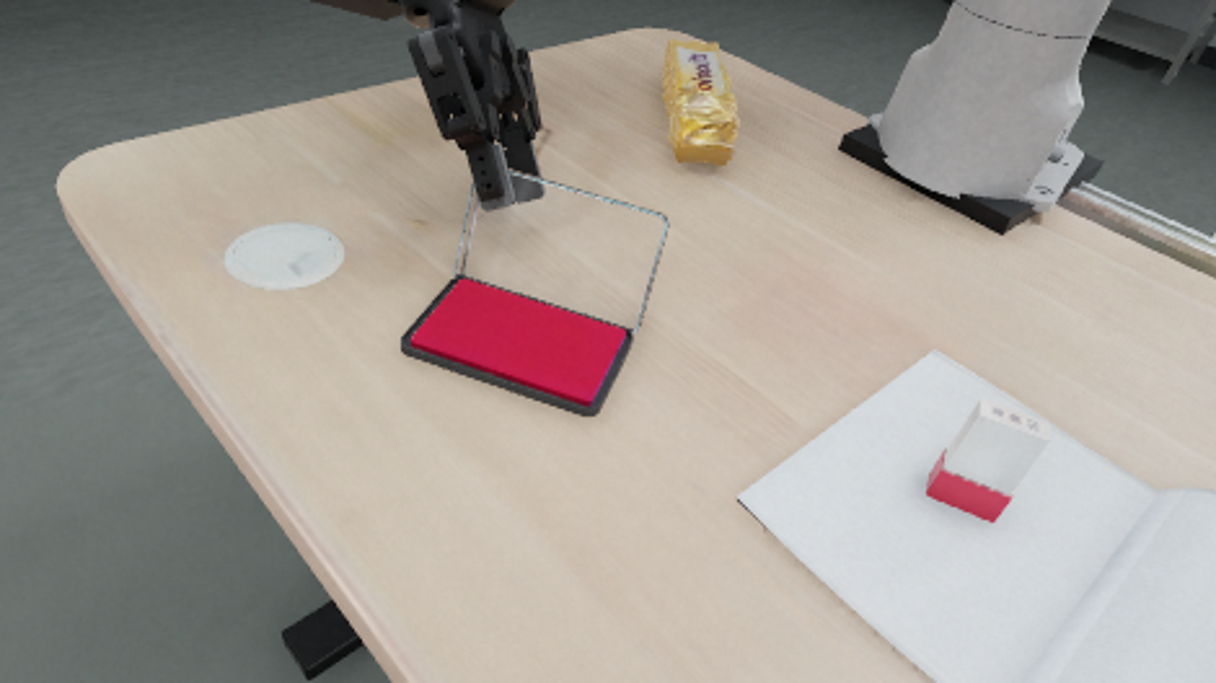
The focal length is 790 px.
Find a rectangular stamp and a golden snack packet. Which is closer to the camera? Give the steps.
Rectangular stamp: pixel (979, 469), depth: about 41.1 cm
Golden snack packet: pixel (702, 104), depth: about 69.6 cm
Comparison: 41.1 < 69.6
Closer: rectangular stamp
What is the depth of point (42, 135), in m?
1.925
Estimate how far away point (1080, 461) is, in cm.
46.8
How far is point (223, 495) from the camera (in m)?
1.203
